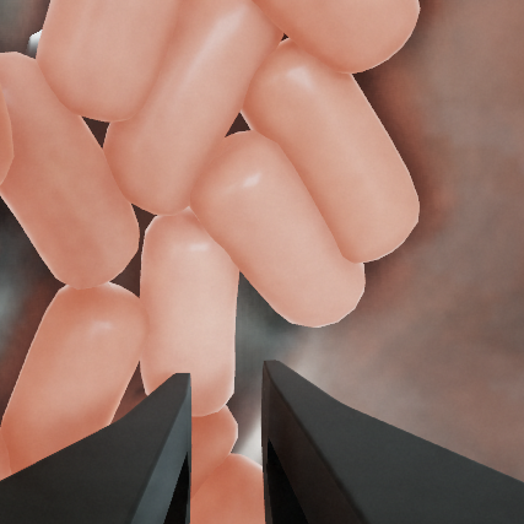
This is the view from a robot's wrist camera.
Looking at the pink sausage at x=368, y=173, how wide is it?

roughly 1.6 cm

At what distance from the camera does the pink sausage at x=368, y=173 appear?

roughly 12.6 cm

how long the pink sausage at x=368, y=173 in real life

roughly 3.9 cm

